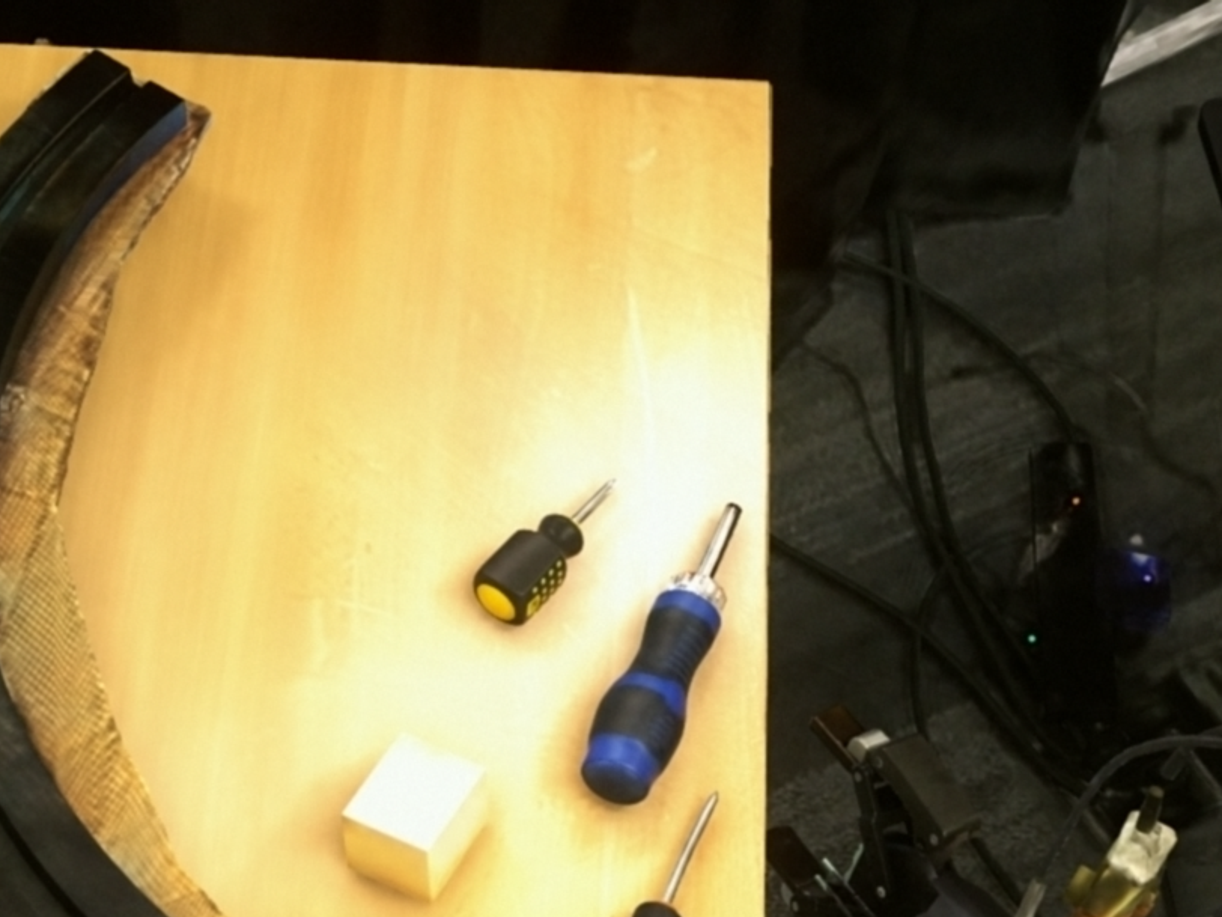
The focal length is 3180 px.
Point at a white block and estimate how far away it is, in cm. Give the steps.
Location: (396, 831)
Edges: (373, 878), (457, 755)
Size in pixels = sqrt((457 - 373)^2 + (878 - 755)^2) = 149 px
Actual size: about 6.8 cm
Distance from the camera = focal length * actual size / size in pixels = 3180 * 6.8 / 149 = 145.1 cm
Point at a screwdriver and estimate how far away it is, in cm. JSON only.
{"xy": [510, 569], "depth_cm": 150.4}
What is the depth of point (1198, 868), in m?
2.450
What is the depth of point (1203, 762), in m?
2.572
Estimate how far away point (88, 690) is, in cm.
141.8
